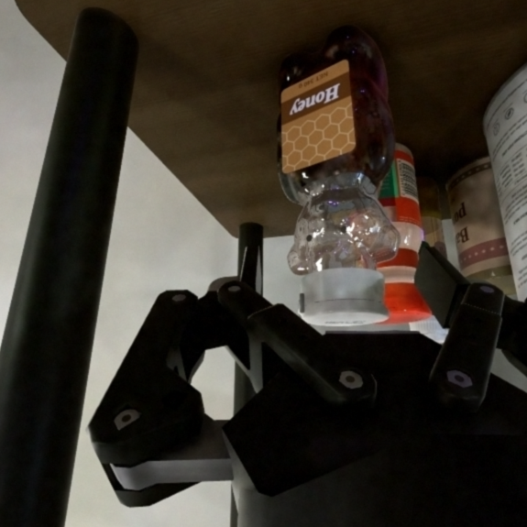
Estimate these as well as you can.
**image from the wrist: is it up or down to get on the honey bottle at column 318, row 88
Answer in JSON.**
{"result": "up"}

**Q: how far are the fingertips from the surface at column 485, row 147? Answer in centimetres. Answer in JSON.**
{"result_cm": 17.8}

**Would the hand remain short of the honey bottle at column 318, row 88 following a 1.6 cm forward move along its axis? Answer in JSON.**
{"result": true}

**find the forward offset of the surface at column 286, row 47 from the fingertips along the gripper's axis
Answer in centimetres. Answer in JSON.**
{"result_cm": 6.5}

**Work out how far left or right the honey bottle at column 318, row 88 is from the claw. Answer in centimetres. Answer in JSON. Use signs: + is right.**
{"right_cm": -1.0}

**What translation, sideways and vertical only, points the jaws at the surface at column 286, row 47? Answer in centimetres. Answer in JSON. Positive means right and up.**
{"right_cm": -2.5, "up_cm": 9.4}

